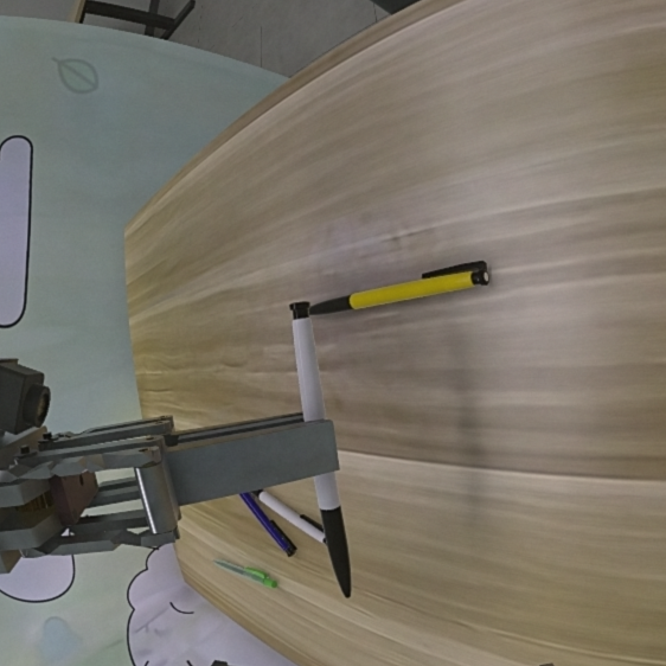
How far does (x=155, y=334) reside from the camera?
52.8 cm

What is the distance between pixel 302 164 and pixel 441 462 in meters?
0.23

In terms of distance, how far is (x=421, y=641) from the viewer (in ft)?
0.85

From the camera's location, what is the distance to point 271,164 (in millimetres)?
325

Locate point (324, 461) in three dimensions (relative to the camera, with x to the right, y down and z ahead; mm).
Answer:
(-4, 50, 161)

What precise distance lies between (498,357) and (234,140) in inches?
12.17

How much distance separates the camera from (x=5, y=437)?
0.481 ft

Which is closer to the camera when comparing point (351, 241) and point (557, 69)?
point (557, 69)

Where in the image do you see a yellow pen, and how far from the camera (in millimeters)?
(453,282), 211 millimeters

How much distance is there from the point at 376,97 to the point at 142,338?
0.47 m

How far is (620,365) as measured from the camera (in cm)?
16.0

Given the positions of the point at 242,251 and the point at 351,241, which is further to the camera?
the point at 242,251

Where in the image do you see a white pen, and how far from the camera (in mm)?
[306,359], 173 mm

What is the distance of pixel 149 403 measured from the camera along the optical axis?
0.58 m

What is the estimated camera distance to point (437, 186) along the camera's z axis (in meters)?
0.22

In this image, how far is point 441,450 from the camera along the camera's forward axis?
0.23m

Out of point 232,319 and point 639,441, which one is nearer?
point 639,441

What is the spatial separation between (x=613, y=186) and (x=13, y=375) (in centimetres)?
26.2

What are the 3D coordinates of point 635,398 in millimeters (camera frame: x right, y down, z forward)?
(136, 28, 155)
